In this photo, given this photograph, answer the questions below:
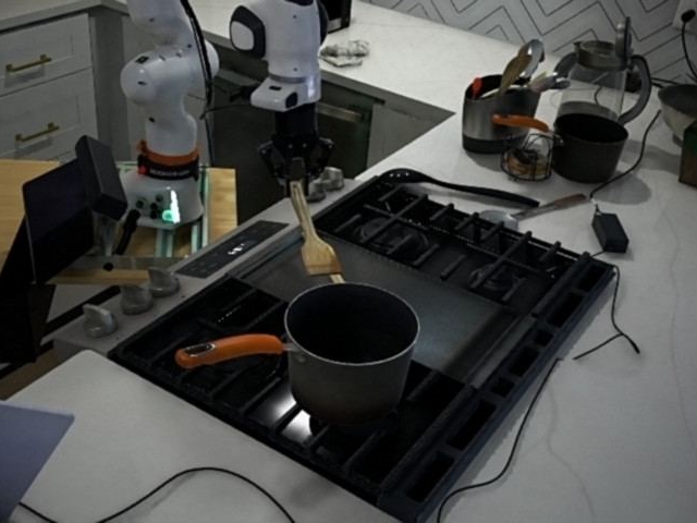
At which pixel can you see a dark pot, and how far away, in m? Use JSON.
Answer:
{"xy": [596, 150], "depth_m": 1.943}

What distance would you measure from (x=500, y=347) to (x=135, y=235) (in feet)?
3.206

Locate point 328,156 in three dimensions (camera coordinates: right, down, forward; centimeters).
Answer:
(-3.6, -18.7, 154.4)

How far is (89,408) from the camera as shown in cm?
126.5

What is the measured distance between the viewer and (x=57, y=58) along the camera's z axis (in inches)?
112.09

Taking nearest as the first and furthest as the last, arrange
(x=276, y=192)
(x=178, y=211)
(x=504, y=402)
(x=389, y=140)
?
(x=504, y=402), (x=178, y=211), (x=389, y=140), (x=276, y=192)

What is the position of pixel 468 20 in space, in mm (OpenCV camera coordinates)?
(398, -797, 2865)

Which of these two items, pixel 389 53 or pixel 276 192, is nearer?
pixel 389 53

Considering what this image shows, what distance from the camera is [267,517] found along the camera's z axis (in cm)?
112.4

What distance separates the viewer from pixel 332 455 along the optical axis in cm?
125.0

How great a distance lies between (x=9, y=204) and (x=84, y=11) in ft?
3.505

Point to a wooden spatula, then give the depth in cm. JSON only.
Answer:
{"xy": [321, 264], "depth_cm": 139.0}

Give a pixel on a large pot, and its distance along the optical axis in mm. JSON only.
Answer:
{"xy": [345, 381], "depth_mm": 1161}

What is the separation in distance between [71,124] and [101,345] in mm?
1822

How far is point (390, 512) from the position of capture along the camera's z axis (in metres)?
1.130

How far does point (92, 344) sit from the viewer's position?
54.47 inches

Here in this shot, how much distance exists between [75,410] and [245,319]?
13.70 inches

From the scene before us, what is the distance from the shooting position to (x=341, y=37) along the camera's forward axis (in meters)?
2.727

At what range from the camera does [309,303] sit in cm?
128.5

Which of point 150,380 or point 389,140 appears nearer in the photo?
point 150,380

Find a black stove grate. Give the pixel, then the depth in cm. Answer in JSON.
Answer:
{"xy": [346, 201], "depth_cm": 179.0}
